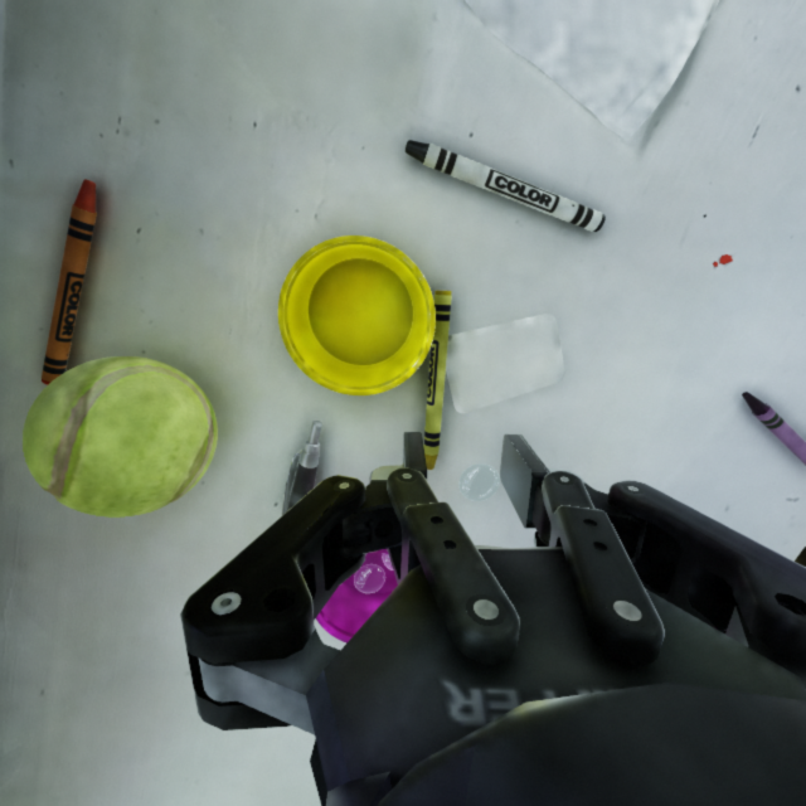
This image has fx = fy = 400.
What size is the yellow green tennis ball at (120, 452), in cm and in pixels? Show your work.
Real size: about 5.9 cm
Edge pixels: (120, 356), (120, 517)
Size in the image = 517 - 356 = 161 px
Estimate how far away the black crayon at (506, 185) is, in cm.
16.5
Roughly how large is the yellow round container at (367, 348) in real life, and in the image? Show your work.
Real size: about 5.9 cm
Edge pixels: (357, 235), (357, 395)
Size in the image = 395 - 235 = 160 px
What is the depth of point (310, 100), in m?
0.158
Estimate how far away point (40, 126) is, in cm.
15.6
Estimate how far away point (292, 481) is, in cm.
20.6
